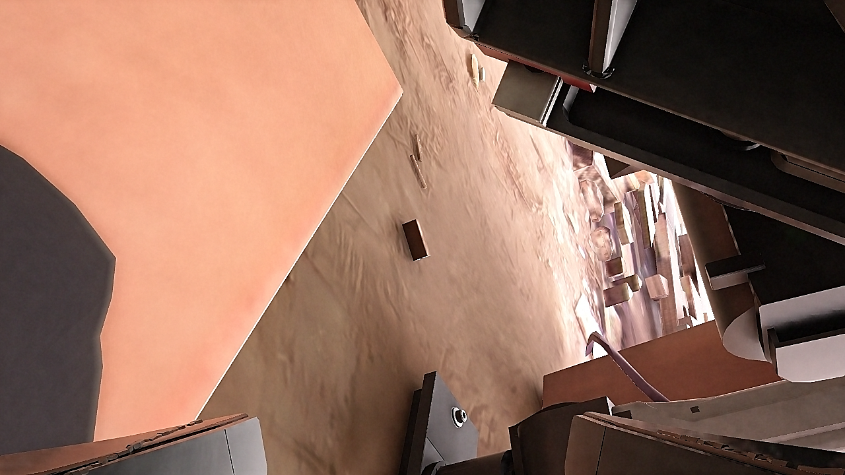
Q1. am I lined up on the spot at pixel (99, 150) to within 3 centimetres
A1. no

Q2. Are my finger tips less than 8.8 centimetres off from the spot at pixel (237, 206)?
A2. no

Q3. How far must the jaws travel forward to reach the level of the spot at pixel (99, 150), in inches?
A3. 2.9 inches

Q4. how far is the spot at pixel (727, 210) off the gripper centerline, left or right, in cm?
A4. 9.3 centimetres right

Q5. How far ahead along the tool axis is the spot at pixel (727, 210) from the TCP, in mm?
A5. 125 millimetres

